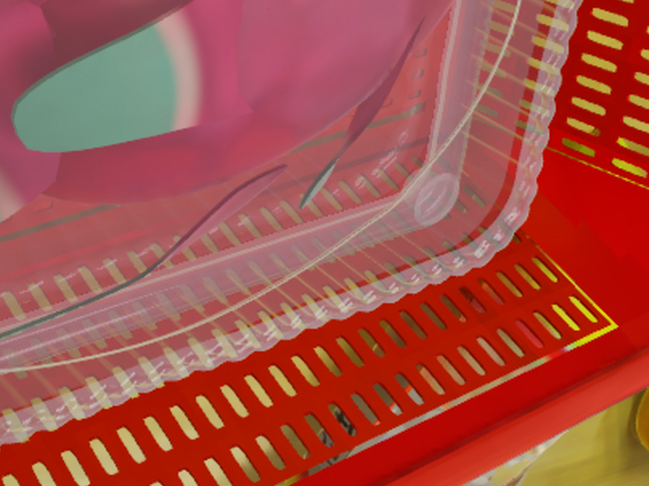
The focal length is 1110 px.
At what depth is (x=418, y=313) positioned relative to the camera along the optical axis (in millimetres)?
298

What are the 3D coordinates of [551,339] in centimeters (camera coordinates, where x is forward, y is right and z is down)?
(30.3, 6.1, 2.6)

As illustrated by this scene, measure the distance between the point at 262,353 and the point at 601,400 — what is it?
0.095 metres

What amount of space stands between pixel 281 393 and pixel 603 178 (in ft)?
0.400

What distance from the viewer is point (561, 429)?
29.9 centimetres

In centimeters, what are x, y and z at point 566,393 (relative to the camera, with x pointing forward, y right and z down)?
(29.2, 6.2, 3.9)

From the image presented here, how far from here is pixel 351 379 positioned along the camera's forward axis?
0.278 m

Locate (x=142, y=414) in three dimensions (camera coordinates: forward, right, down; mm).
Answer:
(256, -42, 40)

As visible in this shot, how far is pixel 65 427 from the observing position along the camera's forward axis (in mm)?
249

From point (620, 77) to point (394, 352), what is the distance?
0.100 metres

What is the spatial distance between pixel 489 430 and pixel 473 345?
0.026 meters

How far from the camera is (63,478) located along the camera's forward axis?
0.240 m

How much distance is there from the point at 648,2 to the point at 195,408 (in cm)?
15.8

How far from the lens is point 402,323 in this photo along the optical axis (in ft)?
0.967

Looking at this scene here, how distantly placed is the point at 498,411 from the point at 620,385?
4.3cm

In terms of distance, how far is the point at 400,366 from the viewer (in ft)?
0.933

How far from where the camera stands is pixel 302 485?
255 mm

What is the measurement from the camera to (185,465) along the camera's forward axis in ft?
0.819
